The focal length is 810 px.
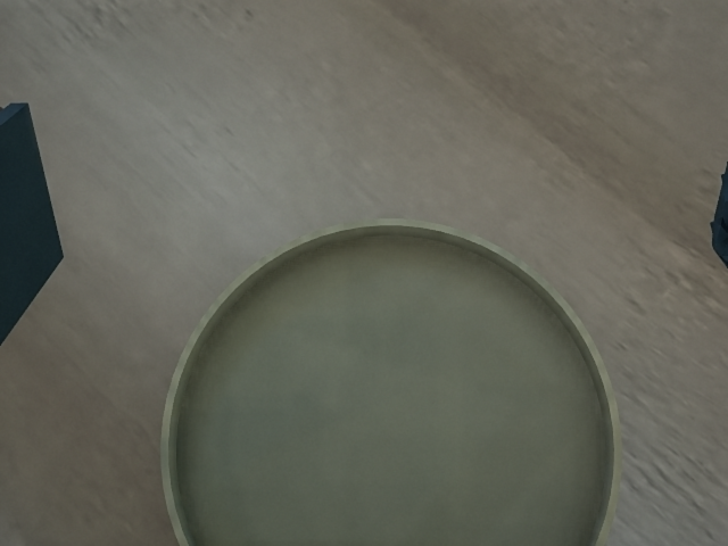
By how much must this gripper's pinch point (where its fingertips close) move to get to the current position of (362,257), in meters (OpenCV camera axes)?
(-0.002, 0.009, 0.008)

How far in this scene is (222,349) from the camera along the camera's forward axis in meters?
0.102

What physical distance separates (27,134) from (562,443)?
72mm

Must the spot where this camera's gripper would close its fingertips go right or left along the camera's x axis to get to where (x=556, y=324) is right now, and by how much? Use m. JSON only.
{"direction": "right", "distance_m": 0.022}

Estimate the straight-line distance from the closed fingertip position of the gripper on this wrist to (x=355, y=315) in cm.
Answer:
1.8

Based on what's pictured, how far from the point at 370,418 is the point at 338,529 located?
13 millimetres

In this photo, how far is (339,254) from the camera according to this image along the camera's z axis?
0.344 ft

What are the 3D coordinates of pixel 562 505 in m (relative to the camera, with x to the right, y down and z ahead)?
(0.023, 0.027, 0.095)

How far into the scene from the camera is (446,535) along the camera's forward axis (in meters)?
0.095

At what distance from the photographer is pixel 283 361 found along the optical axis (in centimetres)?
10.1

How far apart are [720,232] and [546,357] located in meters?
0.025

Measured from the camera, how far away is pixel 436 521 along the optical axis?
95mm

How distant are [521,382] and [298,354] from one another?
0.028 m

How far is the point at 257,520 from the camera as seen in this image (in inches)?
3.77

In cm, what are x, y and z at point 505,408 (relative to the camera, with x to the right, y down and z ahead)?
(1.7, 1.7, 9.9)

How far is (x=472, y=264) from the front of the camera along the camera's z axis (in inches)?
4.09

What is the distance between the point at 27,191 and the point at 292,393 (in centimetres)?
3.9

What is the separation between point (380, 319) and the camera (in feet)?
0.335

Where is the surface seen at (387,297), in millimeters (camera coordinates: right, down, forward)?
(3, 3, 103)

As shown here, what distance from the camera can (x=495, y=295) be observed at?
10.3cm
